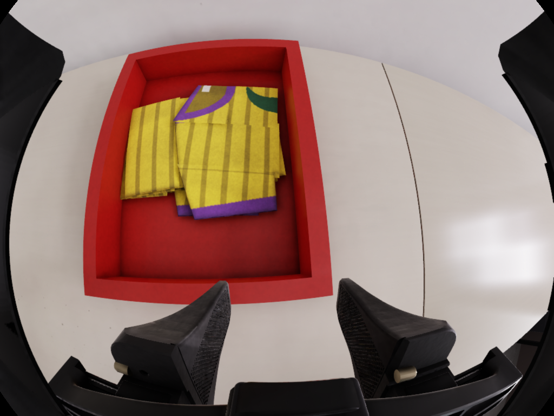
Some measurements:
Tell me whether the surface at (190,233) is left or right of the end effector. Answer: Left
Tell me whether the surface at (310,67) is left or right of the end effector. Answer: Right
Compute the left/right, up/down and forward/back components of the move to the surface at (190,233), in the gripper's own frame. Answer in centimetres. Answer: 11.4 centimetres to the left, 2.0 centimetres down and 15.6 centimetres forward
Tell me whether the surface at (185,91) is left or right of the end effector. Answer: Left
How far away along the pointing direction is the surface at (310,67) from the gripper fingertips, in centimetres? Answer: 30.9 centimetres
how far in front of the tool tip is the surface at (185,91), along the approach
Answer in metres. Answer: 0.251 metres
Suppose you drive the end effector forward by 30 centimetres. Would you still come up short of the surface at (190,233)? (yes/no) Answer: No
